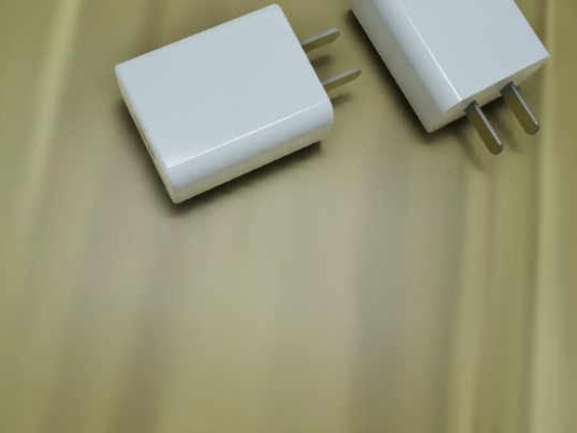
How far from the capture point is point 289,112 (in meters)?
0.172

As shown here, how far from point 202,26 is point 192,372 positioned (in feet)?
0.323

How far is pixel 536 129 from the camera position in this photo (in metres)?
0.190

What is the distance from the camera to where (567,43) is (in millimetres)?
213

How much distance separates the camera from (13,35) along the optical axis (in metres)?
0.192

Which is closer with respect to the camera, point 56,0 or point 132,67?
point 132,67

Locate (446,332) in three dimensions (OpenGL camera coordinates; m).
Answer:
(0.043, -0.032, -0.187)

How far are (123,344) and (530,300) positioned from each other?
11.2 cm

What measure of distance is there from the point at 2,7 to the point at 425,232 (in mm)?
135

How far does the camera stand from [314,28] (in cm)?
20.4

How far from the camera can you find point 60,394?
0.564 feet

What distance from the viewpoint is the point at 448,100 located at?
180 mm

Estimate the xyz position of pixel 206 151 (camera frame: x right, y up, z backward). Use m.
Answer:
(-0.020, 0.016, -0.167)

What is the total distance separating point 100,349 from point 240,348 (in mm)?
36

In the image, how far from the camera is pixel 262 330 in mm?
181

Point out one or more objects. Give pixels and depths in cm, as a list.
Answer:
- white plug [249, 64]: 17.4 cm
